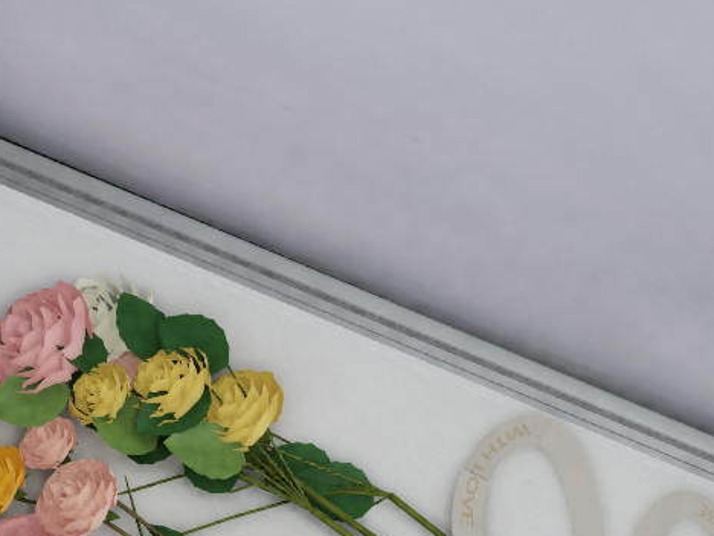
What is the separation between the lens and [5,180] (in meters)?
2.774

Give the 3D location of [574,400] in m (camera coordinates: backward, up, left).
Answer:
(-2.737, -0.095, -0.155)

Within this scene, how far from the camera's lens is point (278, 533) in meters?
2.666

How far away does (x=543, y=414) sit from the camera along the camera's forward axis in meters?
2.688

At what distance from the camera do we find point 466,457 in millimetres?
2680

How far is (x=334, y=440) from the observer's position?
2684mm

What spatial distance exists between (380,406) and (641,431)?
192 mm

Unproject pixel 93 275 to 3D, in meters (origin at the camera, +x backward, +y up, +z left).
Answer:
(-2.718, -0.005, 0.187)

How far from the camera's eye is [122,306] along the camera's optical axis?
2678 millimetres

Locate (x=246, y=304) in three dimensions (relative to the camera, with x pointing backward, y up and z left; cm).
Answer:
(-271.1, -2.6, 7.8)

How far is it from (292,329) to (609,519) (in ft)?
0.857

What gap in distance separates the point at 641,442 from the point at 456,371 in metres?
0.141

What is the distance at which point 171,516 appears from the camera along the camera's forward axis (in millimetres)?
2669

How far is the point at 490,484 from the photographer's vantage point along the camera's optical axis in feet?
8.774

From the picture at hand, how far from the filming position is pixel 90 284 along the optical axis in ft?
8.907

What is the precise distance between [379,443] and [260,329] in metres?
0.118

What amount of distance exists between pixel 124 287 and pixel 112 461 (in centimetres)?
12.7

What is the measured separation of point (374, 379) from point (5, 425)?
0.262 metres
